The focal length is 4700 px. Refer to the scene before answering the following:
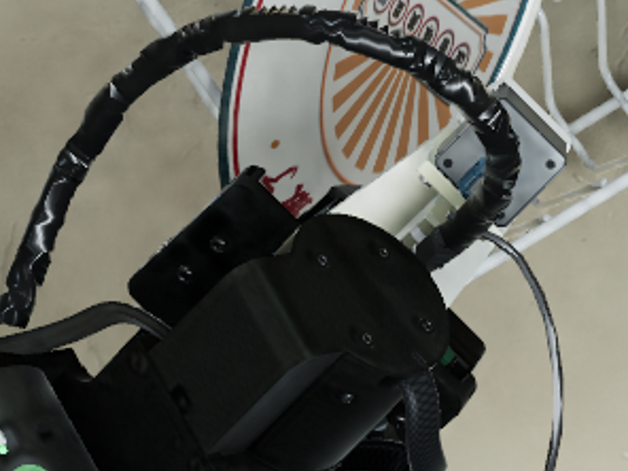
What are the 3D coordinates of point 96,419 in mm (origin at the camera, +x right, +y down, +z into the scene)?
(-64, 54, 1388)

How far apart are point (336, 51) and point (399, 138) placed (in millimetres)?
73

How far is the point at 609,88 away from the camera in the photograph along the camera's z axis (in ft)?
5.944

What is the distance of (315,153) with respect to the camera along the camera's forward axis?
165.3 centimetres

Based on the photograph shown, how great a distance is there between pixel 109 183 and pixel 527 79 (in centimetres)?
16.9

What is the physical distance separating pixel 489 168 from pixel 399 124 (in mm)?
239

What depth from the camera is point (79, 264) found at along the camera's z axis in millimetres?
1814

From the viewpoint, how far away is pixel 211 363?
135.4cm

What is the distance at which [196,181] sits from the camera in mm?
1827

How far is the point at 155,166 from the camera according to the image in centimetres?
182.9

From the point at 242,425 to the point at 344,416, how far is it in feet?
0.101

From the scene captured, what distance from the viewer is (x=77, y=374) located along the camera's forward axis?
139.6 cm

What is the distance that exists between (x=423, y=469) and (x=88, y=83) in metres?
0.505

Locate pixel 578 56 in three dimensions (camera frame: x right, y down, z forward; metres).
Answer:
(0.104, -0.070, 1.846)

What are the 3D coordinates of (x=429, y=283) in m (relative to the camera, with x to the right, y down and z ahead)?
(0.034, 0.014, 1.383)

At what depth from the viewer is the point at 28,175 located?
1828 millimetres

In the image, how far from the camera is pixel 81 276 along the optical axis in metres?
1.812
